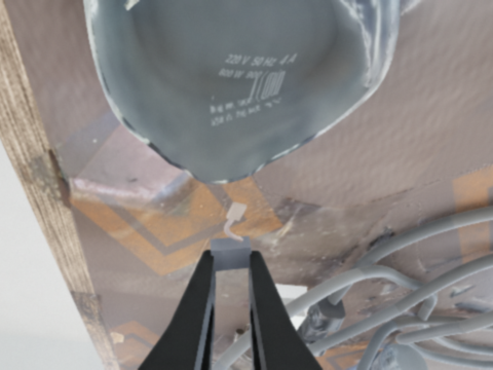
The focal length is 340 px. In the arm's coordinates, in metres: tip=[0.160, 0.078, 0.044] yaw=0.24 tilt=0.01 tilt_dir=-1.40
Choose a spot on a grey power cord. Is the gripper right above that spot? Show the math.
Grey power cord: pixel (321, 301)
Spot straight below the gripper: (232, 119)
Gap right in the picture: about 0.075 m
Gap up in the picture: about -0.166 m
Picture right, in the arm's axes = (cos(yaw), sin(yaw)) = (cos(0.24), sin(0.24)) = (0.971, 0.238)
Picture up, in the arm's axes = (-sin(yaw), cos(yaw)) = (-0.238, 0.971)
Move = gap right * picture right + gap up * picture up = 0.075 * (0.971, 0.238) + (-0.166) * (-0.238, 0.971) = (0.112, -0.143) m
Target = tip + move = (0.160, 0.078) + (0.112, -0.143) = (0.272, -0.065) m
Length of the move = sqrt(0.112^2 + (-0.143)^2) = 0.182 m
Lined up (within 0.02 m)? 0.182 >= 0.02, so no
